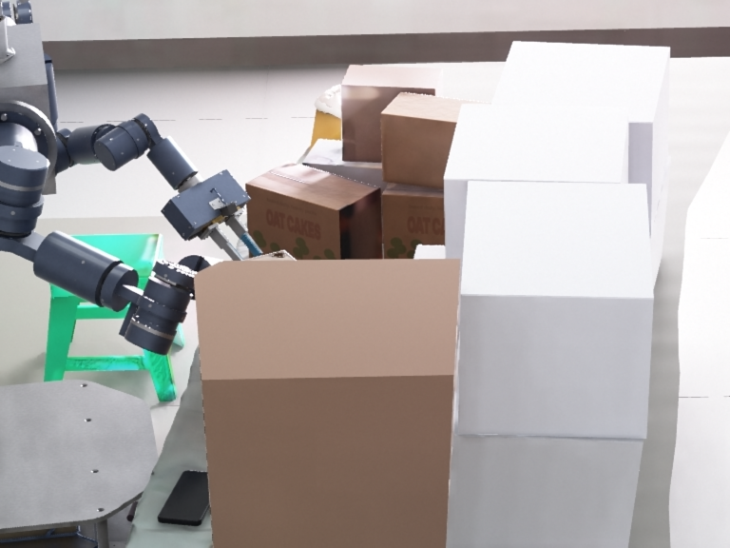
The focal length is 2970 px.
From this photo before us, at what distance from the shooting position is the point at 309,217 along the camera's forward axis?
573.1cm

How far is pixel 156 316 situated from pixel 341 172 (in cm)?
129.7

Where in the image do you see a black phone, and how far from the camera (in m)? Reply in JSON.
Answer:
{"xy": [186, 510], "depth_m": 4.978}

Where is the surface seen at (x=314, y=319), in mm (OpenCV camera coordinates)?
(-77, 68, 4469)

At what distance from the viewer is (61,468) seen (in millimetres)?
5362

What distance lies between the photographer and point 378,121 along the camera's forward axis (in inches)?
230.19

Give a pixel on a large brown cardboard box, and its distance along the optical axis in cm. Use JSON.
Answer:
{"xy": [304, 459], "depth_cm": 437.4}

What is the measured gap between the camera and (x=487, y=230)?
4.854m

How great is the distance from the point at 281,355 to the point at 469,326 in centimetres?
41.8

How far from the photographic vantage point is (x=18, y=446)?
214.19 inches

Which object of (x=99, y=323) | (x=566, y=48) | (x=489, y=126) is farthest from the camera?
(x=99, y=323)

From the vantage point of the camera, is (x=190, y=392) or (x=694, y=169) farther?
(x=694, y=169)

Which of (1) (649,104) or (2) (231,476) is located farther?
(1) (649,104)

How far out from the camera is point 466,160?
5.117 metres

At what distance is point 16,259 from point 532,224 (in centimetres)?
249.2

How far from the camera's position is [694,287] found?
22.506 feet

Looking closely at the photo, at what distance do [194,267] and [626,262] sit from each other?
27.21 inches

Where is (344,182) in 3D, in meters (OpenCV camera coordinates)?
(-0.040, -0.179, 5.796)

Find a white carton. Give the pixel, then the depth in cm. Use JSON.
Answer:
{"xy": [530, 341], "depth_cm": 466.8}

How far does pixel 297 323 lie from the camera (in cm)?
445.7
